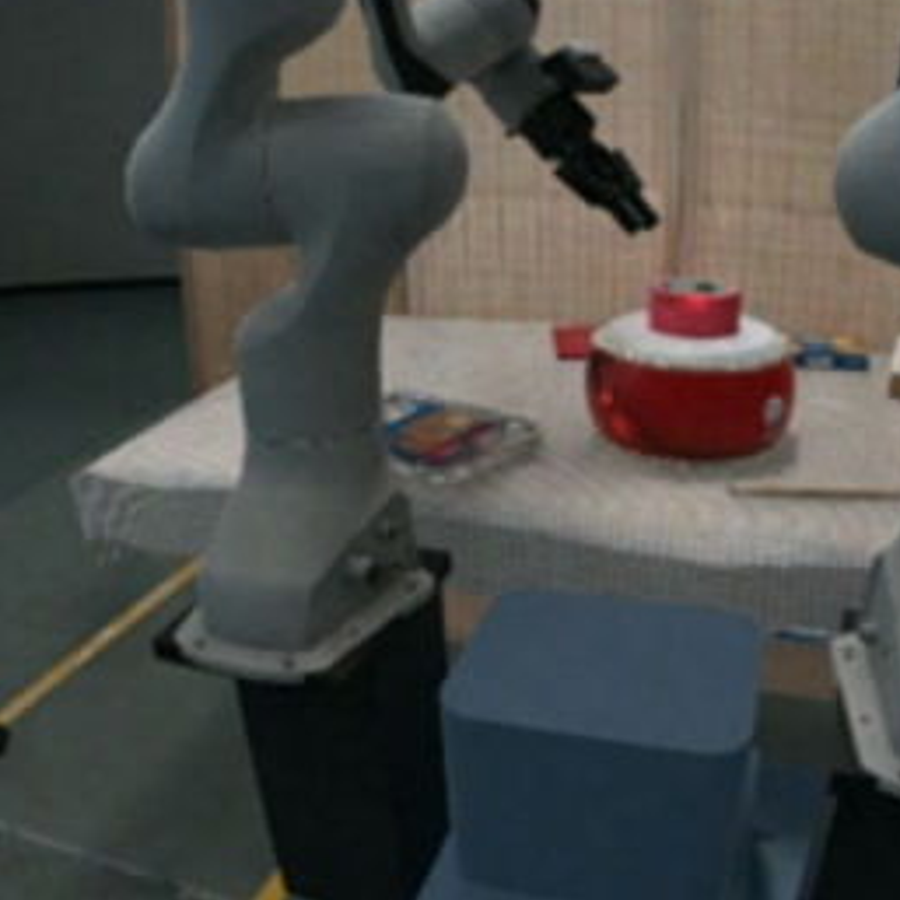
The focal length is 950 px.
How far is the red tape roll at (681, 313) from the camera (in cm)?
103.0
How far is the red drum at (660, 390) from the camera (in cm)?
103.6
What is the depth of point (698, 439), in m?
0.966
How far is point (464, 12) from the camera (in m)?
0.812
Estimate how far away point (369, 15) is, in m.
0.780
